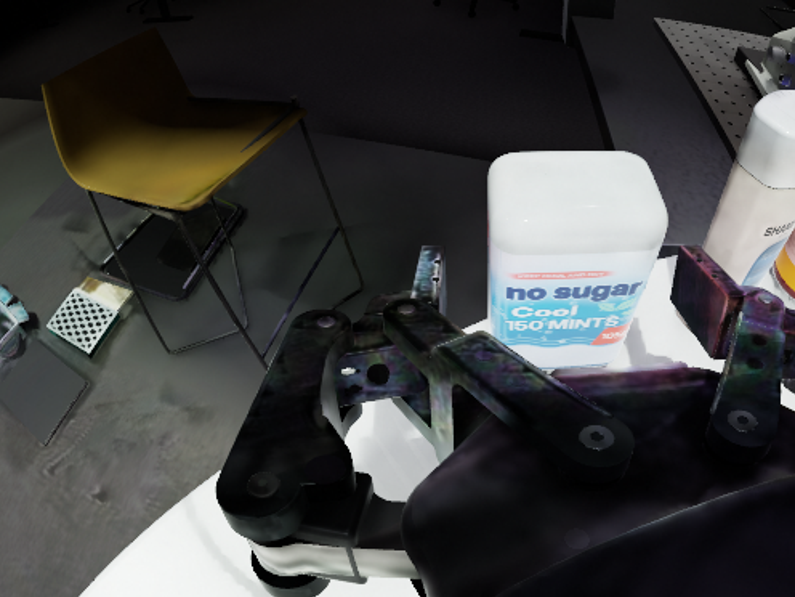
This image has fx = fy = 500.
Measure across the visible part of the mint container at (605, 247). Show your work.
Real span ~ 5.6 cm
Opposite edges: (489, 260), (655, 260)
Span in the image = 655 - 489 = 166 px
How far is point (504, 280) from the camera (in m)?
0.166
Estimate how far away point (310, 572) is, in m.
0.065
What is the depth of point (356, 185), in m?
1.956
